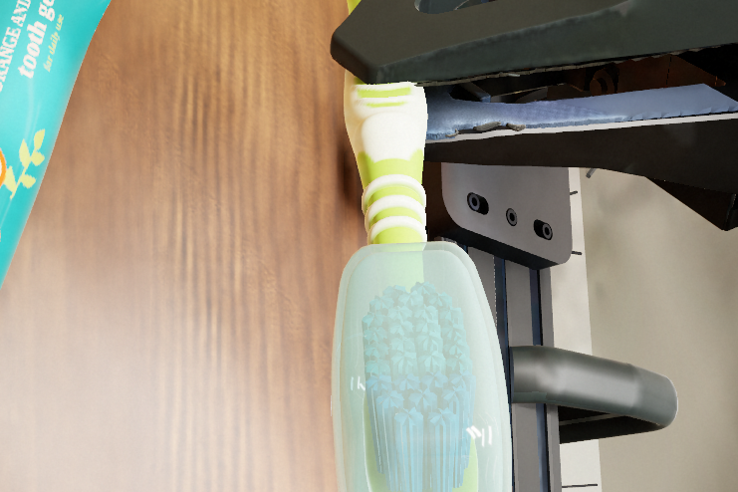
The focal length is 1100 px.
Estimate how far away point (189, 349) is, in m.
0.292
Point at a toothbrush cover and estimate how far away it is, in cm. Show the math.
Location: (419, 348)
Edges: (332, 418), (508, 407)
Span in the image = sqrt((508 - 332)^2 + (418 - 407)^2) = 176 px
Actual span: about 1.8 cm
Distance from the camera = focal length * actual span / span in the image = 1100 * 1.8 / 176 = 11.2 cm
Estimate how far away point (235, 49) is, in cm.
32.2
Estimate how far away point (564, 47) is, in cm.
16.8
